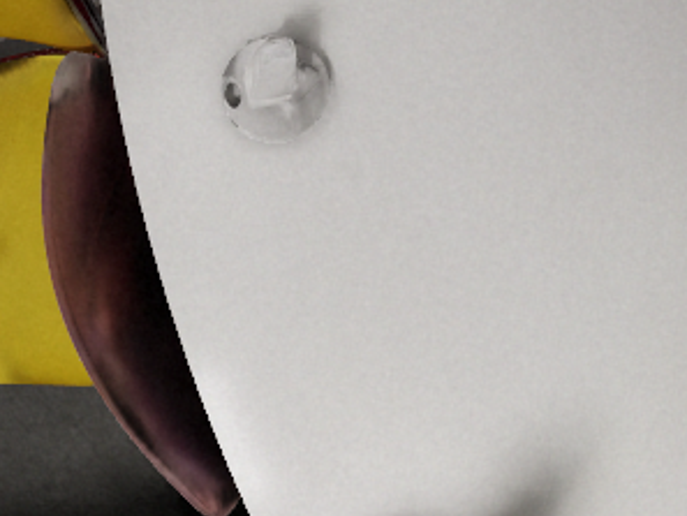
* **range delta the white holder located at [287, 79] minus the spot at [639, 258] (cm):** -14.9
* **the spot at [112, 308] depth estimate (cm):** 44.6
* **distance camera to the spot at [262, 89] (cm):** 37.2
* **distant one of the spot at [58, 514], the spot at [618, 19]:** spot at [58, 514]
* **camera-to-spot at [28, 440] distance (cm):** 112.5
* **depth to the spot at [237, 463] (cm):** 46.3
